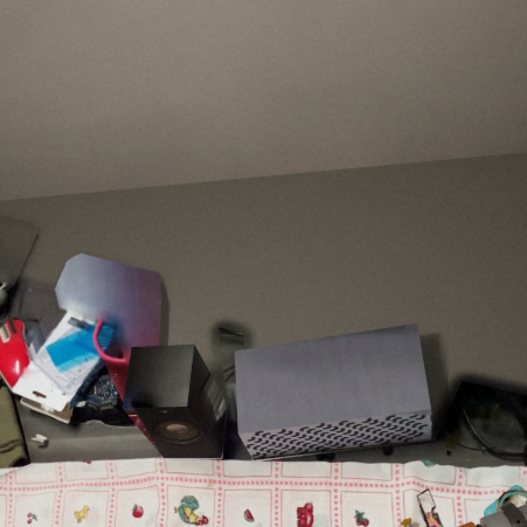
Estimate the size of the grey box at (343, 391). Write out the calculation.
Real span ≈ 23.5 cm
Edge pixels: (237, 404), (426, 381)
Span in the image = √((426 − 237)² + (404 − 381)²) = 190 px
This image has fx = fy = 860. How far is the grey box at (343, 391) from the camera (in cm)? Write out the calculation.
Depth = focal length × real span / span in the image = 860 × 23.5 / 190 = 106.4 cm
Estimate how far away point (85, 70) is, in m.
1.42
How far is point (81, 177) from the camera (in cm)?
167.8
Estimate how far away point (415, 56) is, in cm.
131.5
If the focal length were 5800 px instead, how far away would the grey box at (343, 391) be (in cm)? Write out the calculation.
Depth = focal length × real span / span in the image = 5800 × 23.5 / 190 = 717.4 cm
